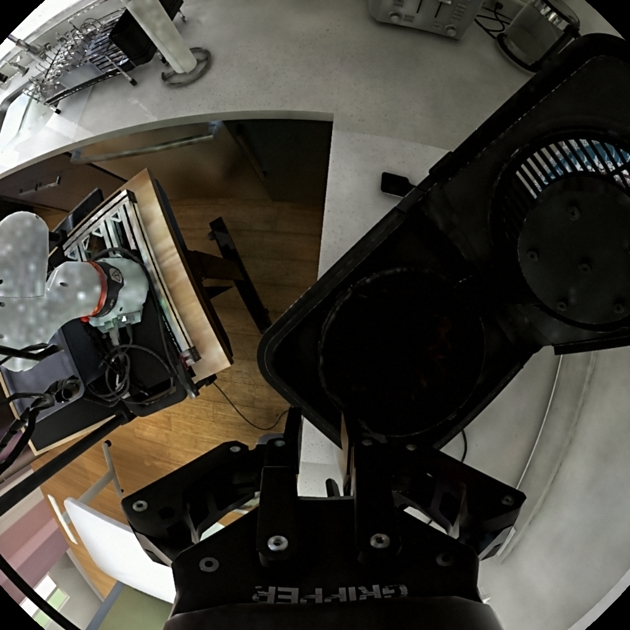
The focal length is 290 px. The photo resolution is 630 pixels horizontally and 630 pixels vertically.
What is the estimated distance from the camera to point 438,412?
22.0cm

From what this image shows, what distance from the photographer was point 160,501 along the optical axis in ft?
0.223

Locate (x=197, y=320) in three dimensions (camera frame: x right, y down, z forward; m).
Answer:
(-0.291, 0.014, 0.666)

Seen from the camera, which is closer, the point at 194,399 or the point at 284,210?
the point at 284,210

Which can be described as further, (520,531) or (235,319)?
(235,319)

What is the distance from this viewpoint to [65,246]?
61.0 cm

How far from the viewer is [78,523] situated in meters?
0.871

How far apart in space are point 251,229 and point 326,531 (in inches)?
58.44

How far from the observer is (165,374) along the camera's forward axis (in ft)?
2.049

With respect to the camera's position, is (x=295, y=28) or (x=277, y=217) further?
(x=277, y=217)

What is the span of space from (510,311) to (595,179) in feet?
0.424

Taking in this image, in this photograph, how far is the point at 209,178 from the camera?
0.996m

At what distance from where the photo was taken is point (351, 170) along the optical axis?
0.505m

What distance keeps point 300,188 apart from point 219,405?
1.226m

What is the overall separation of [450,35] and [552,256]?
77.6cm

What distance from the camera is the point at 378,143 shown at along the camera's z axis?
19.53 inches

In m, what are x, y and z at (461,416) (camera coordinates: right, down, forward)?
(0.122, 0.085, 0.206)
